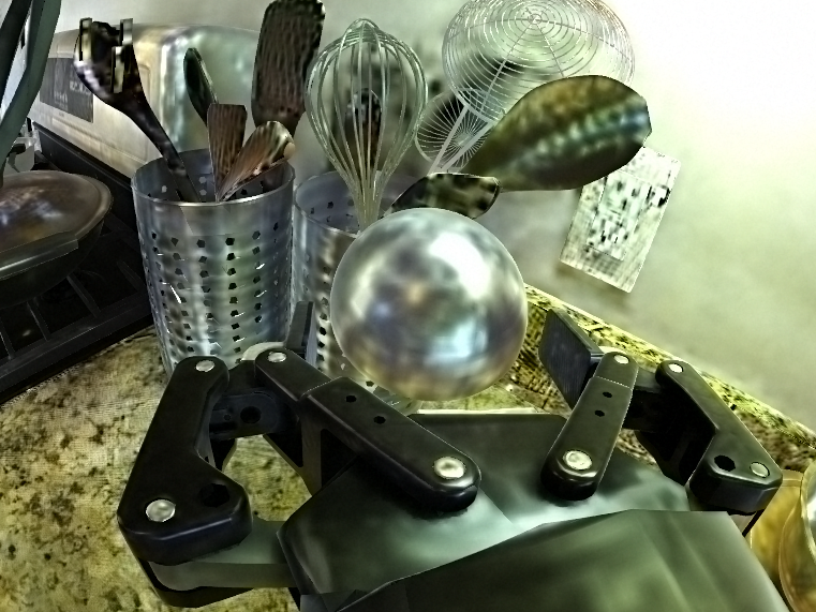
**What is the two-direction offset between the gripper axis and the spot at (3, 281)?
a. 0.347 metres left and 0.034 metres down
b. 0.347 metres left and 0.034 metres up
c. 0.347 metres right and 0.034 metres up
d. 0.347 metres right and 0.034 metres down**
a

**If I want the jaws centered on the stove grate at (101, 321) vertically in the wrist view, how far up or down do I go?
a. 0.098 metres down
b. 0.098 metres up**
a

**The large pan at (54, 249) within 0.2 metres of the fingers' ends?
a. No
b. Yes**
a

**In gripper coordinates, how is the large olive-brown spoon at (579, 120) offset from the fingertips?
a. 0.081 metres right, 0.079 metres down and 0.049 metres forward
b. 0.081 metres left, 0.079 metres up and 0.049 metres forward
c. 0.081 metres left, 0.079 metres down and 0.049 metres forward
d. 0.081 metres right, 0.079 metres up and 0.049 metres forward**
d

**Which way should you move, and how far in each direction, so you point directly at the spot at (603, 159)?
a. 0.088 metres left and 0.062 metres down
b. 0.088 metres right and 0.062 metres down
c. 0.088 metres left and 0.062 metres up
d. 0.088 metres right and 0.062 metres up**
d

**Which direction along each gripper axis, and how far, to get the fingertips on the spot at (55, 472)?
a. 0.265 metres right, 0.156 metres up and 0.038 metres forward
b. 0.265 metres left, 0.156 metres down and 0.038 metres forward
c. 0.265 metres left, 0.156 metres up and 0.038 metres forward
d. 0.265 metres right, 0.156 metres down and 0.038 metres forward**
b

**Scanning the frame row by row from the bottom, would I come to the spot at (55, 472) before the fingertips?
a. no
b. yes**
b

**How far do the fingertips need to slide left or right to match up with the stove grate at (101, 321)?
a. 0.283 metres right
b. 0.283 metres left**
b

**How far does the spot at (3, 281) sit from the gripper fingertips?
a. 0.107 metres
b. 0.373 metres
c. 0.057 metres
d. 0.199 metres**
b

